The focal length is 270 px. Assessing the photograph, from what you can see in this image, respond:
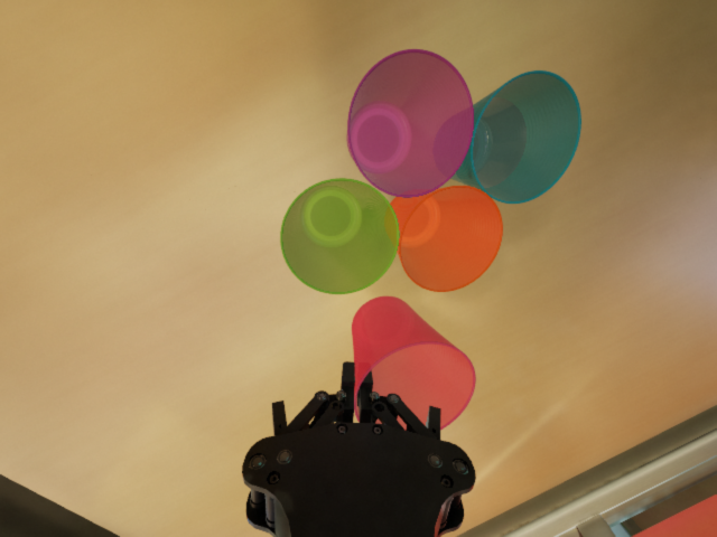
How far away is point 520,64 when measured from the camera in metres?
0.226

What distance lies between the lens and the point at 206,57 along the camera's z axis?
0.619ft

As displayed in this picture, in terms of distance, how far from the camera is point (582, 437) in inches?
17.77

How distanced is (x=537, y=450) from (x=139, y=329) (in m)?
0.575

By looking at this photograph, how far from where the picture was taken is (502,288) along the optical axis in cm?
30.8

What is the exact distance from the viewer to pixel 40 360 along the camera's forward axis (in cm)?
24.5

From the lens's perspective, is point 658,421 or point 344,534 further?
point 658,421

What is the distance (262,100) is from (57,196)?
0.167 m

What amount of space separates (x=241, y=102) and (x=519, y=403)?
482 millimetres

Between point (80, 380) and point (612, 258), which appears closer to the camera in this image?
point (80, 380)

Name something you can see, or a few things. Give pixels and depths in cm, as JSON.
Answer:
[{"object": "teal blue plastic cup", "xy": [538, 153], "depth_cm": 20.0}, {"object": "orange red plastic cup", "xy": [450, 254], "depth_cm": 23.1}, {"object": "green plastic cup", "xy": [343, 235], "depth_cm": 25.2}, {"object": "purple plastic cup", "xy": [410, 131], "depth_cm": 22.5}]

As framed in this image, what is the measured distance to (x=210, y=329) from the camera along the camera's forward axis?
0.263 metres

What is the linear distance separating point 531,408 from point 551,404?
0.033 metres

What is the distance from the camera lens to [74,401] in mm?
265

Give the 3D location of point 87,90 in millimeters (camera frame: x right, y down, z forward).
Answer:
(-182, -120, 184)

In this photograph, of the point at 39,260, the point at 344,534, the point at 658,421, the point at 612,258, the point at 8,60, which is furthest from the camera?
the point at 658,421

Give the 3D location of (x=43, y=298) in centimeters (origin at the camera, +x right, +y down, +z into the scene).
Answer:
(-26.1, 2.5, 22.6)

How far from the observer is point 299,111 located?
0.210m
